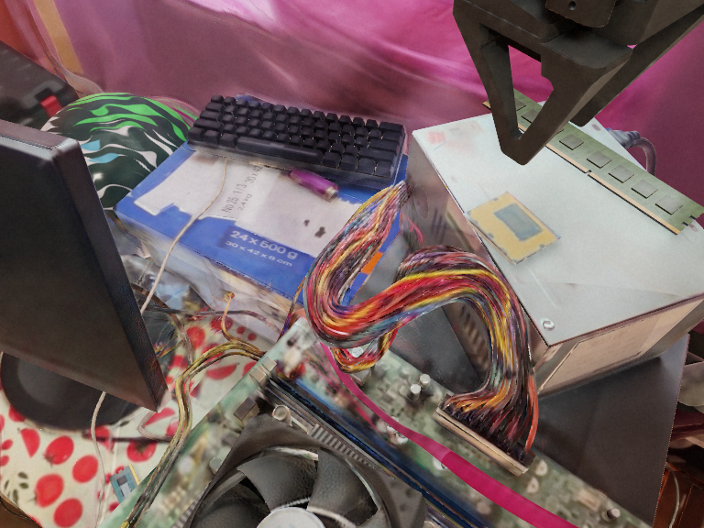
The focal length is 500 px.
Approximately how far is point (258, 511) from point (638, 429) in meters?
0.21

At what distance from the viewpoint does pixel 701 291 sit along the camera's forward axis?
0.23 m

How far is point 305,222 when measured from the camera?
2.062ft

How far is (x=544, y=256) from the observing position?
24.1 cm

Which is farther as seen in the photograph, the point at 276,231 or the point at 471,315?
the point at 276,231

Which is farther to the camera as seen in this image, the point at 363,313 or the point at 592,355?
the point at 592,355

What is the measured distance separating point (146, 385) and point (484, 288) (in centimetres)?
36.1

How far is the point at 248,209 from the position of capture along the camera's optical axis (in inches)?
25.29

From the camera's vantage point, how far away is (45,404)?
26.64 inches

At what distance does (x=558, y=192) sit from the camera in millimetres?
265

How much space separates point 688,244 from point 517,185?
86 mm

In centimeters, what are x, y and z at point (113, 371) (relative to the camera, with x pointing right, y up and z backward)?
(-22.0, -9.9, -46.1)

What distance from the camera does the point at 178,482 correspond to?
250 mm

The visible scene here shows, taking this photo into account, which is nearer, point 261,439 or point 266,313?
point 261,439

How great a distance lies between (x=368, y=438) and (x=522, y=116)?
0.674ft

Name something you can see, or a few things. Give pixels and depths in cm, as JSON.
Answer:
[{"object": "blue cardboard box", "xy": [221, 238], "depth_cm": 61.6}, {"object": "blue rectangular box", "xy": [272, 210], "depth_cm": 64.1}, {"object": "black keyboard", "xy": [239, 125], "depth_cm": 69.4}, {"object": "gold processor chip", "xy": [503, 235], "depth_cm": 24.3}, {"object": "pink flat cable", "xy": [477, 478], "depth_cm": 21.2}, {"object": "green ram stick", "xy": [599, 158], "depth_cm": 27.8}]

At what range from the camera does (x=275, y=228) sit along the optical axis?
62.3cm

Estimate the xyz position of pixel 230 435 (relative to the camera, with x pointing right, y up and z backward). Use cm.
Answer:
(-6.4, -9.1, -26.4)
